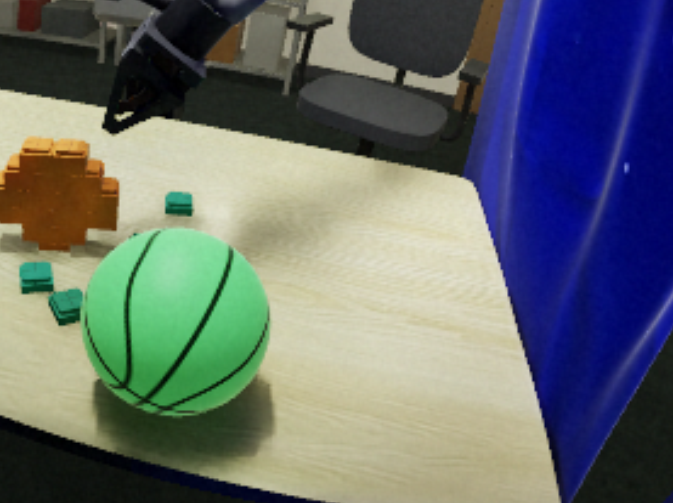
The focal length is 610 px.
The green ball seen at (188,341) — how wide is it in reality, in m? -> 0.129 metres
